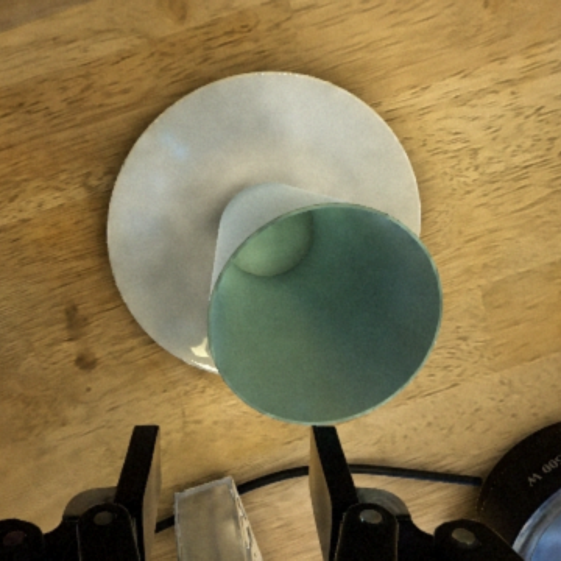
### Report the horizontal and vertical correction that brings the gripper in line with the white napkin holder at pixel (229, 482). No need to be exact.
0 inches left, 5 inches down.

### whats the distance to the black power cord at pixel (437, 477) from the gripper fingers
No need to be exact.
~11 inches.

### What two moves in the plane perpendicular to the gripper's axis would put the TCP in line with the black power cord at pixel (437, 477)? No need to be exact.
5 inches right, 6 inches down.

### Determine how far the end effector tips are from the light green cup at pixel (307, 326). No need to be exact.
~5 inches.

